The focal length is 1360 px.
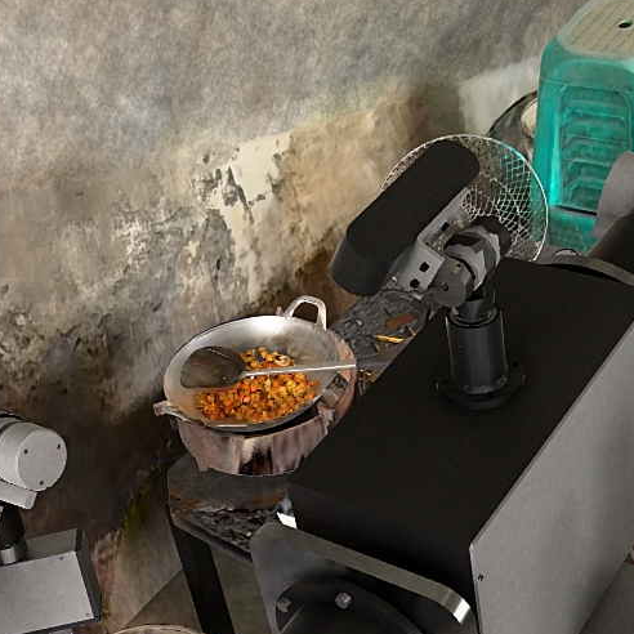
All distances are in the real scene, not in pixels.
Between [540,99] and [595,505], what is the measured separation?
1.634m

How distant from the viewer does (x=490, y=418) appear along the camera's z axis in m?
1.063

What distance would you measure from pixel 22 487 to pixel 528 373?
0.455m

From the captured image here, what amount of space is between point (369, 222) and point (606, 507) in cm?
36.2

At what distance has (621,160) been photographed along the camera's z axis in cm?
144.4

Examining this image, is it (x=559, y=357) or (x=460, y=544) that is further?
(x=559, y=357)

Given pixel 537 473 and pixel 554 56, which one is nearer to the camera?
pixel 537 473

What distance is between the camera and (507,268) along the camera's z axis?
1221 millimetres

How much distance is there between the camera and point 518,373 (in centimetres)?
109.1

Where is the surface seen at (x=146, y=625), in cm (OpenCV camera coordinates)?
(-26.9, 48.7, 214.1)

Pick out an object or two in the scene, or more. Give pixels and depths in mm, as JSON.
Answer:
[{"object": "wire mesh skimmer", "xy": [460, 222], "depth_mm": 2526}, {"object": "silver wok", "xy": [255, 334], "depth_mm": 2216}]

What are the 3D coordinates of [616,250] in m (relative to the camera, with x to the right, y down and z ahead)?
(0.288, -0.064, 1.310)

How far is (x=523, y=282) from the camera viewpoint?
3.935 feet

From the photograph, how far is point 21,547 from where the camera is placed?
4.242 feet

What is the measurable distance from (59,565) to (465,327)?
0.491 m

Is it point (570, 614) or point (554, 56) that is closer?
point (570, 614)

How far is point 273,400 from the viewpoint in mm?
2153

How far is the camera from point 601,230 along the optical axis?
1422mm
